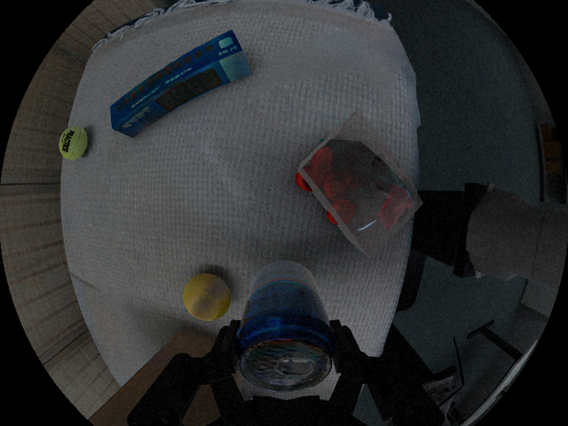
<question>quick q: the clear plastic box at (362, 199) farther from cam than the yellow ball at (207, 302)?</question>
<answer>No.</answer>
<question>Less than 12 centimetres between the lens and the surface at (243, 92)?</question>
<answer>No.</answer>
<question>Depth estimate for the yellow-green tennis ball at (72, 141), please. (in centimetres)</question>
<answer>18.4 centimetres.</answer>
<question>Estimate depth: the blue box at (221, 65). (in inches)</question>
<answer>7.3 inches.</answer>
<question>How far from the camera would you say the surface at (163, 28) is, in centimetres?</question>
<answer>21.1 centimetres.</answer>
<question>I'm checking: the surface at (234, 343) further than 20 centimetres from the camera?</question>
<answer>No.</answer>
